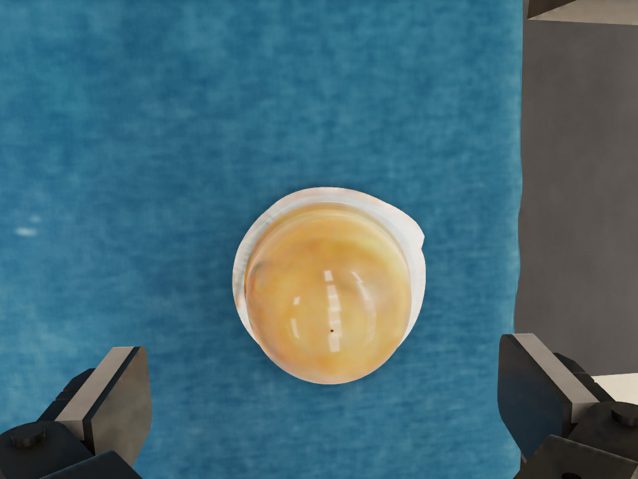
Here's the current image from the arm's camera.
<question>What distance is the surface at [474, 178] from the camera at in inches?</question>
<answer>From where the picture was taken, the surface at [474, 178] is about 10.8 inches away.</answer>
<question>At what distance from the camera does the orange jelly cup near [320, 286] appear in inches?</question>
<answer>Measured from the camera, the orange jelly cup near [320, 286] is 8.8 inches away.</answer>
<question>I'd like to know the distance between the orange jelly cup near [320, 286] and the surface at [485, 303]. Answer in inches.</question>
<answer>The segment joining the orange jelly cup near [320, 286] and the surface at [485, 303] has a length of 4.0 inches.</answer>
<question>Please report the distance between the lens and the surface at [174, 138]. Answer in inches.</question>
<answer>The surface at [174, 138] has a depth from the camera of 10.5 inches.</answer>
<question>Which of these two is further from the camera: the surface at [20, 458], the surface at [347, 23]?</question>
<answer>Of the surface at [20, 458] and the surface at [347, 23], the camera is farther from the surface at [347, 23].</answer>
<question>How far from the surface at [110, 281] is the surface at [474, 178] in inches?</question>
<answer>The surface at [110, 281] lies at a distance from the surface at [474, 178] of about 6.8 inches.</answer>
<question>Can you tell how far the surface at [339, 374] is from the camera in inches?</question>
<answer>The surface at [339, 374] sits 9.2 inches from the camera.</answer>
